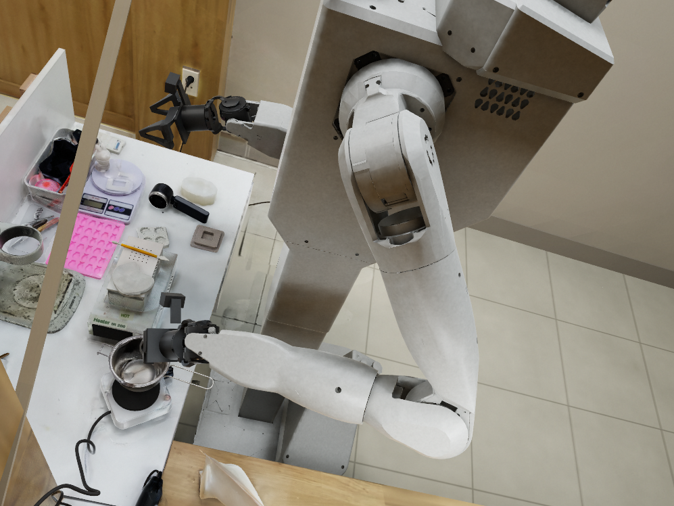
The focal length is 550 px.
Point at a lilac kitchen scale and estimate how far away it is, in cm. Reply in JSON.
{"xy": [102, 205], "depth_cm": 154.9}
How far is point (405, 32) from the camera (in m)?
0.735
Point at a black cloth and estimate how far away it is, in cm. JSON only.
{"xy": [59, 164], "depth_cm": 153.6}
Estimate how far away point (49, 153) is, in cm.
156.4
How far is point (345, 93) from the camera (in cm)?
79.2
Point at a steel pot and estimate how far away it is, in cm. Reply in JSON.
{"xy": [130, 356], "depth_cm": 127.4}
